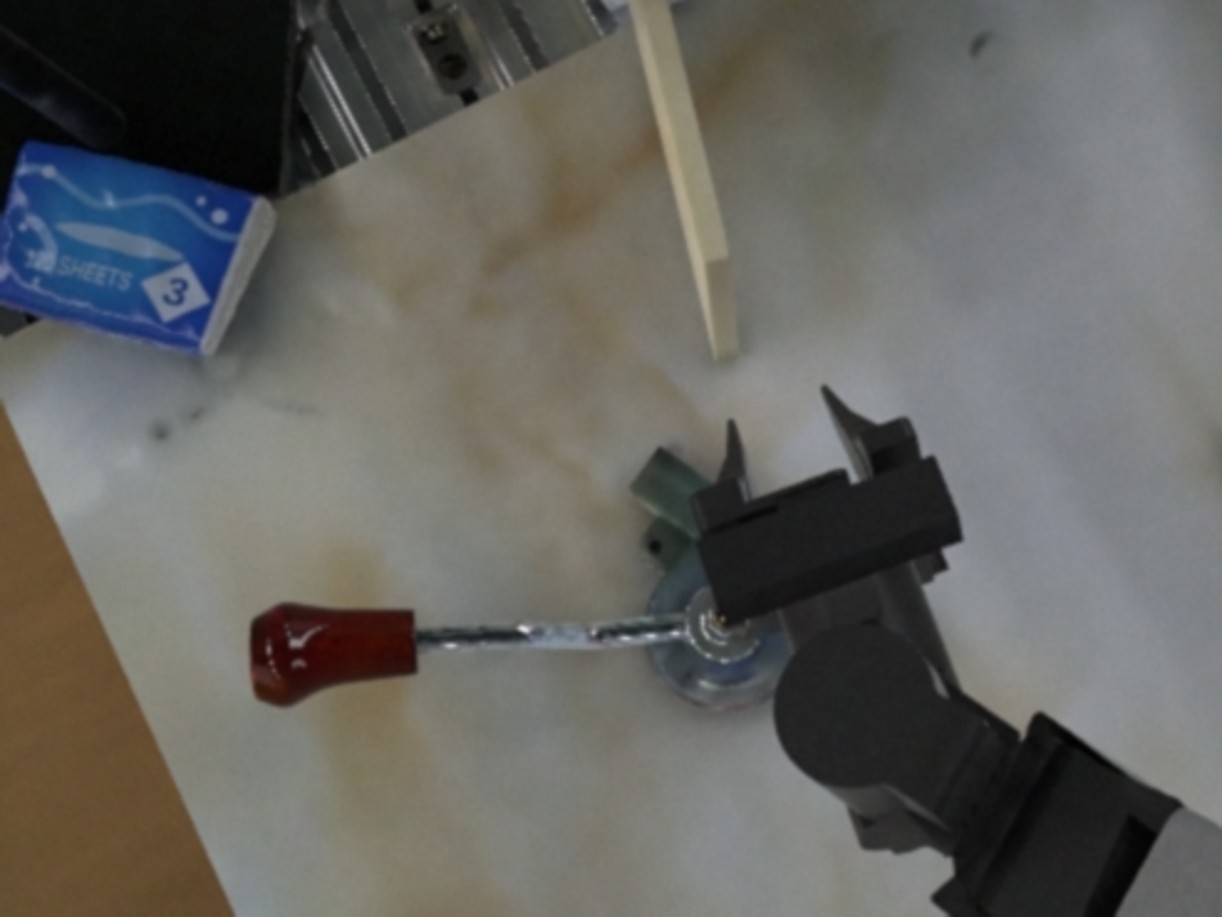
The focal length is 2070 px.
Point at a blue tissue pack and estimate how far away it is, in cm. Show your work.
Location: (120, 266)
Edge pixels: (109, 336), (151, 166)
Apparent size = √((151 − 109)² + (336 − 166)²) = 175 px
True size ≈ 8.3 cm
Distance from the camera = focal length × true size ÷ apparent size = 2070 × 8.3 ÷ 175 = 98.2 cm
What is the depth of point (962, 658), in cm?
97.3
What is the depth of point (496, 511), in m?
0.99
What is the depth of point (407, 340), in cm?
101.3
